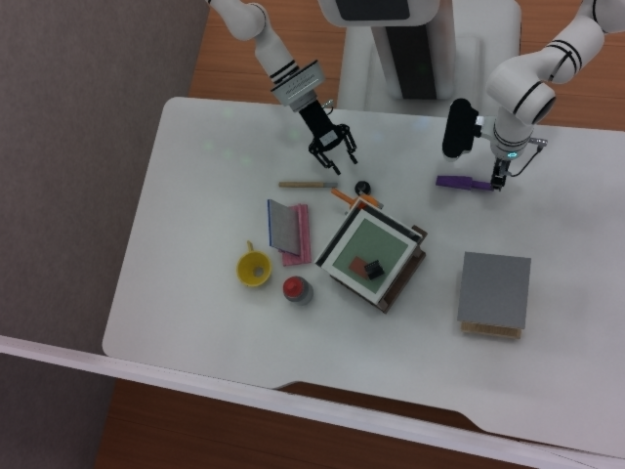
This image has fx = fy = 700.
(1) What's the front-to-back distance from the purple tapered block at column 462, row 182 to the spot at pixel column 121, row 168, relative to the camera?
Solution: 76 centimetres
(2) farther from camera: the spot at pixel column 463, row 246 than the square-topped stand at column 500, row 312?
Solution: yep
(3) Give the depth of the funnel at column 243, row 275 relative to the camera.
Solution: 140 centimetres
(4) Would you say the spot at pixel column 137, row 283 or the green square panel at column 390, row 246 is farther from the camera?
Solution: the spot at pixel column 137, row 283
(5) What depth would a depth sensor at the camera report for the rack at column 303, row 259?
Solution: 140 centimetres
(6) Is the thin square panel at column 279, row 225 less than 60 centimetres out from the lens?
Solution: nope
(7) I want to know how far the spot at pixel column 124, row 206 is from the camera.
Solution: 216 centimetres
